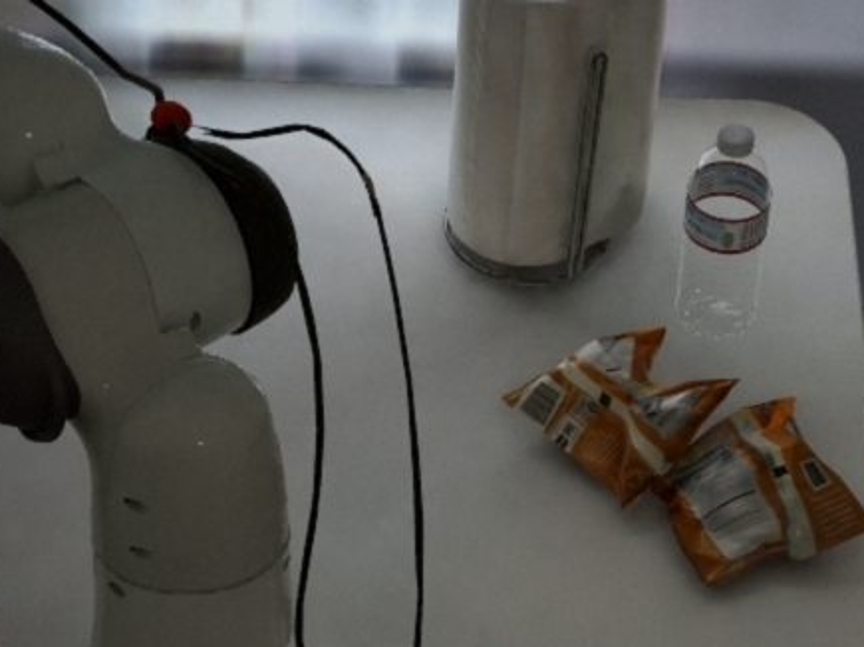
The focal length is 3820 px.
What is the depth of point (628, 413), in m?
2.85
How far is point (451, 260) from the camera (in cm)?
302.6
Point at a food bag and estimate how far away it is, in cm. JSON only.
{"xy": [628, 421], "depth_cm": 285.3}
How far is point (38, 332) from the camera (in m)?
2.02
